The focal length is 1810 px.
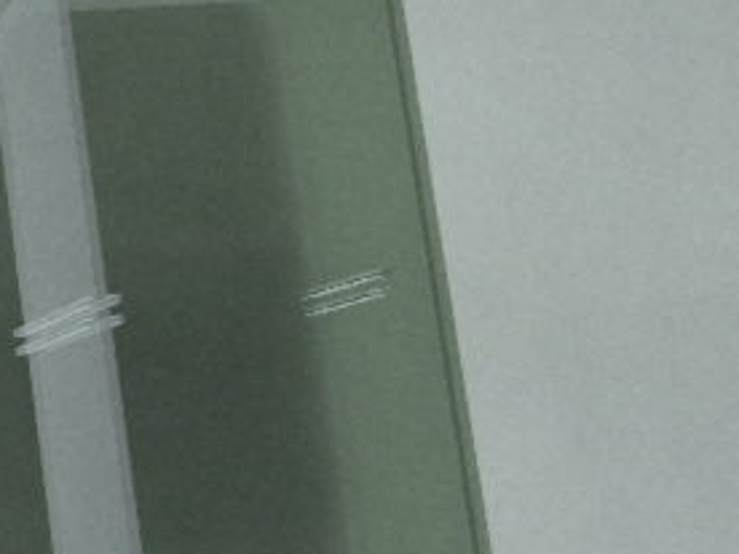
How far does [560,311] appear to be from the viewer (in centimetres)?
33.7

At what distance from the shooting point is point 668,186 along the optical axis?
1.148 ft

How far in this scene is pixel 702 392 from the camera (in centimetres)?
34.7

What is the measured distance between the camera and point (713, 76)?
357 mm

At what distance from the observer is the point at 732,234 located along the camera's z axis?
0.354 meters

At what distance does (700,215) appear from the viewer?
0.352m

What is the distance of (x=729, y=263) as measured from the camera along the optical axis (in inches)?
13.90

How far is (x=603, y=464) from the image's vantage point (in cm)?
33.7
